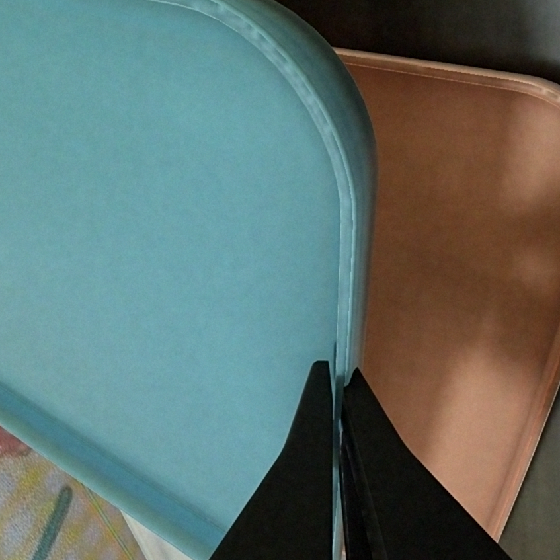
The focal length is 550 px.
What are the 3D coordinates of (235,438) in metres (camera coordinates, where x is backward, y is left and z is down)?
(-0.177, 0.014, 0.051)

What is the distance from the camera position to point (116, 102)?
119 mm

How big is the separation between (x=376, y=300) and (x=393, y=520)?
0.438ft

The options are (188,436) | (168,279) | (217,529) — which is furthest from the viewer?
(217,529)

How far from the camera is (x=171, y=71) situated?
105mm

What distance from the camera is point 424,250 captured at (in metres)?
0.176

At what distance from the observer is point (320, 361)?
0.380 ft

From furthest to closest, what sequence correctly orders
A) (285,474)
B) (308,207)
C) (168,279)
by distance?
(168,279) > (308,207) > (285,474)

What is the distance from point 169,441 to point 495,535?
0.130 meters

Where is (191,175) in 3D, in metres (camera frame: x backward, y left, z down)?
(-0.119, 0.019, -0.022)

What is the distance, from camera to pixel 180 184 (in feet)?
0.401

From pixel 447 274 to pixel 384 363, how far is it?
54 mm

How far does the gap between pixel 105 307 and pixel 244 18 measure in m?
0.124

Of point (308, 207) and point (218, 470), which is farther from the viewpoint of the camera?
point (218, 470)

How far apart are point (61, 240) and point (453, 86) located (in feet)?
0.397

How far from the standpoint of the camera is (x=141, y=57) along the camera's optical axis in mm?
108

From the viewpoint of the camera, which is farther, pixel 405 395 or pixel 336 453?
pixel 405 395

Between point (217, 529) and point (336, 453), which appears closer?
point (336, 453)

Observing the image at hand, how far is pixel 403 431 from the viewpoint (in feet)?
0.752

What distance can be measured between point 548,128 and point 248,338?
0.092 metres

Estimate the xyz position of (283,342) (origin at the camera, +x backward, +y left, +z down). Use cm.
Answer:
(-13.4, -0.1, 1.5)

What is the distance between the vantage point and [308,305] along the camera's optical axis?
121mm

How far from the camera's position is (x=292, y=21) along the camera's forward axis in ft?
0.265
